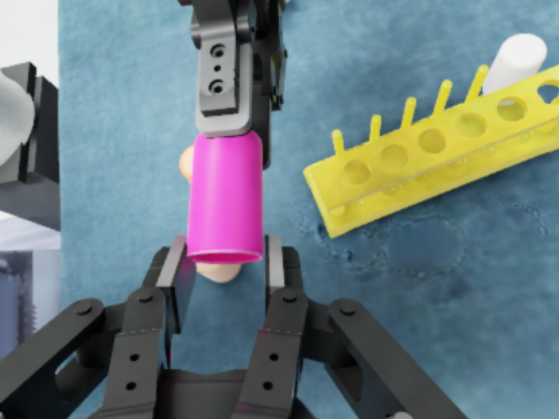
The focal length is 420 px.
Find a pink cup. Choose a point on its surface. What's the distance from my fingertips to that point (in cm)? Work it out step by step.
Where the fingertips would meet: pixel (227, 262), depth ≈ 17.6 cm
Pink cup: pixel (220, 159), depth ≈ 16.6 cm
Ahead = object depth - fingertip depth = 16.6 - 17.6 = -1.0 cm
Right of the fingertips ≈ -0.2 cm
Down from the fingertips ≈ -4.1 cm
Distance = sqrt(ahead^2 + right^2 + down^2) = sqrt((-1.0)^2 + (-0.2)^2 + (-4.1)^2) = 4.2 cm
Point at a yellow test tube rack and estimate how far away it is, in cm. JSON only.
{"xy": [485, 139], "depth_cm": 32.1}
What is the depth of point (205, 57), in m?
0.165
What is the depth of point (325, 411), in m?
0.371
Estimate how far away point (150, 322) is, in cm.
12.7
